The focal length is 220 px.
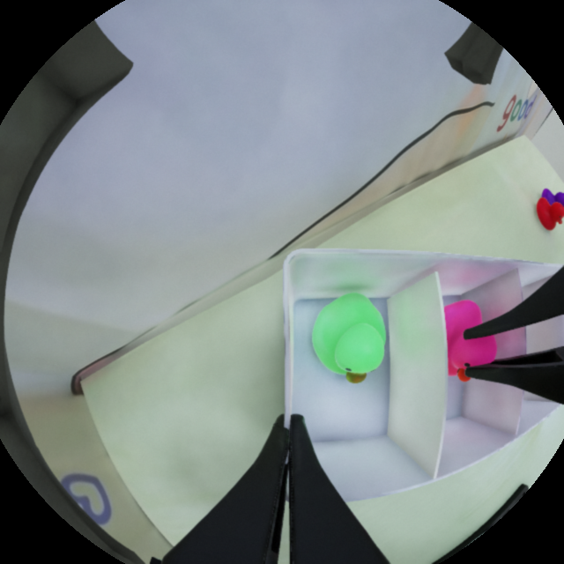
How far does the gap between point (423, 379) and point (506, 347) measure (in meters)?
0.073

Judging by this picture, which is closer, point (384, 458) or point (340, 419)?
point (384, 458)

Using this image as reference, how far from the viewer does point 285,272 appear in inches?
3.33

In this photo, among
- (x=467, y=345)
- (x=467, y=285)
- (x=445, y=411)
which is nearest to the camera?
(x=445, y=411)

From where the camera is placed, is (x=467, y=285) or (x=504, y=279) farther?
(x=467, y=285)

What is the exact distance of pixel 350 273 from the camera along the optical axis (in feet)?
0.358

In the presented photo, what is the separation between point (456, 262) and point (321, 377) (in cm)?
11.2

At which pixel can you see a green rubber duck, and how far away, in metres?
[361,352], 0.099 metres

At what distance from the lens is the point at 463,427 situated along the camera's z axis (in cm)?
9.9

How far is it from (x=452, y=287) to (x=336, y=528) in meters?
0.161

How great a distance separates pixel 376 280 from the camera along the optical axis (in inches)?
4.73

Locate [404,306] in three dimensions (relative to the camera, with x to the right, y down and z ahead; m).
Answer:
(0.076, 0.015, 0.124)

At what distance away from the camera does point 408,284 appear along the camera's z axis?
0.124m

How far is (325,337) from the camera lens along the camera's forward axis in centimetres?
12.8

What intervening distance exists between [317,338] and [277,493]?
9.7 cm

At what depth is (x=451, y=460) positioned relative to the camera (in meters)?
0.067

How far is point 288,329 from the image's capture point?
0.080 metres

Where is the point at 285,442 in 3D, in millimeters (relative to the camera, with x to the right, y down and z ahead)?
(1, 55, 62)
